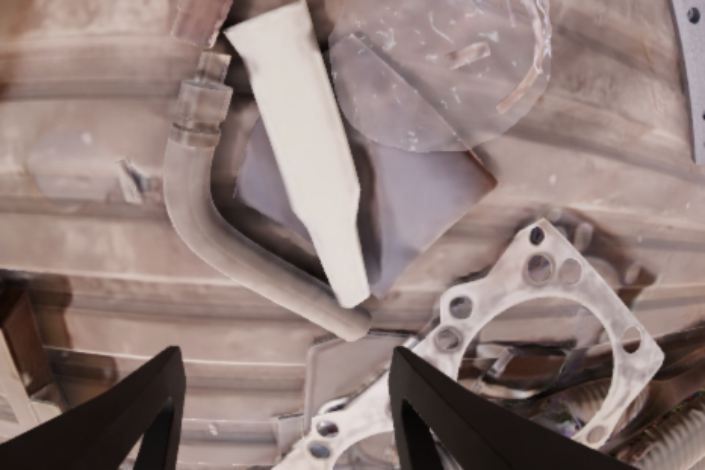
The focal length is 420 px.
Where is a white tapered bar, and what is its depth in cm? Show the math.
Pixel: (301, 102)
Endpoints: (280, 171), (347, 145)
Apparent span = √((347 - 280)² + (171 - 145)²) = 72 px
Physical span ≈ 4.2 cm
Distance = focal length · physical span / apparent span = 420 · 4.2 / 72 = 24.5 cm
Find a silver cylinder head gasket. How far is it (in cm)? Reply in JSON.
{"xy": [587, 290], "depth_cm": 28.9}
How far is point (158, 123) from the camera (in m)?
0.243
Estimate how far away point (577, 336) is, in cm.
38.1
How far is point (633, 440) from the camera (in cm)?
33.9
